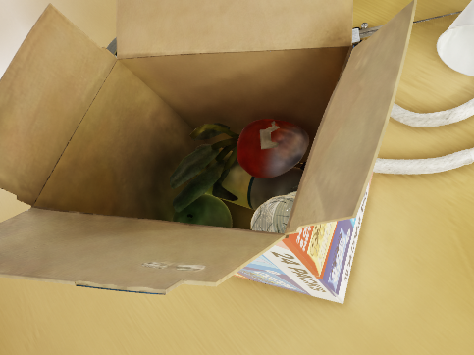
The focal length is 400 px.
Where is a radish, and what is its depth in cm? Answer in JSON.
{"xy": [259, 147], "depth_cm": 42.1}
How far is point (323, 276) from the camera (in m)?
0.36
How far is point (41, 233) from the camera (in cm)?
29.1
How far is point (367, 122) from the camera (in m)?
0.24
